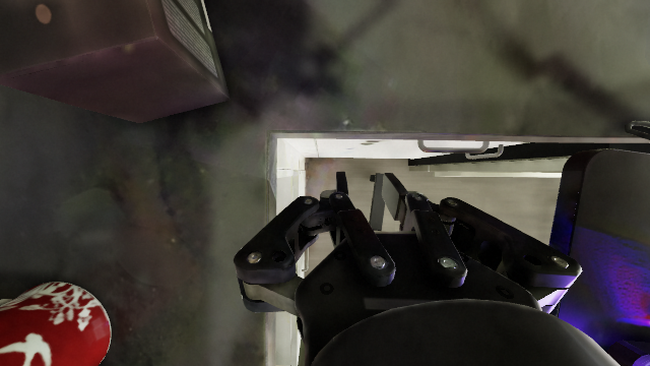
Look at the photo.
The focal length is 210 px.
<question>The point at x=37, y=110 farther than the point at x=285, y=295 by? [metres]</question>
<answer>Roughly 0.104 m.</answer>
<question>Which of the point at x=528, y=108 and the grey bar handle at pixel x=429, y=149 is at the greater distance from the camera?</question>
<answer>Looks like the grey bar handle at pixel x=429, y=149.</answer>
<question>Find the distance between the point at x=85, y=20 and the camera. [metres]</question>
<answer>Somewhere near 0.097 m.</answer>
